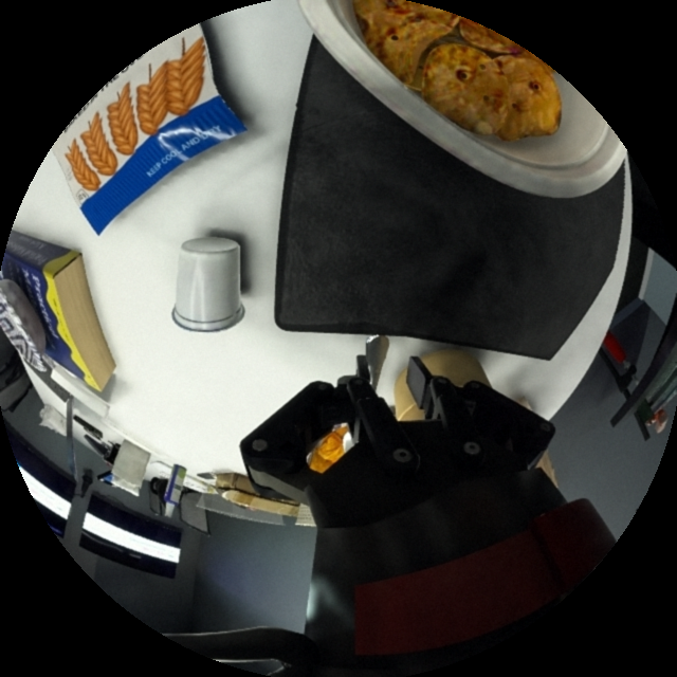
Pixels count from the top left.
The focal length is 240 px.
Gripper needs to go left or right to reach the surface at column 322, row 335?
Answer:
left
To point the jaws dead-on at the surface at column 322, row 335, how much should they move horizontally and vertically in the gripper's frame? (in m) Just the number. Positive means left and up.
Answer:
[+0.048, +0.014]
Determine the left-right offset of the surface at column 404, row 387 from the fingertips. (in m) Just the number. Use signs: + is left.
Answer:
-0.021
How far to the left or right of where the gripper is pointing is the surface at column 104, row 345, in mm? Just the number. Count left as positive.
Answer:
+330
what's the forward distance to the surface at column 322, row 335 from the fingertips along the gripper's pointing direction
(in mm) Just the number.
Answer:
26
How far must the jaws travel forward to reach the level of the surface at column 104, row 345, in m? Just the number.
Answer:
0.023
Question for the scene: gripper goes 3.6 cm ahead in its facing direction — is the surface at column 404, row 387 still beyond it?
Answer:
no
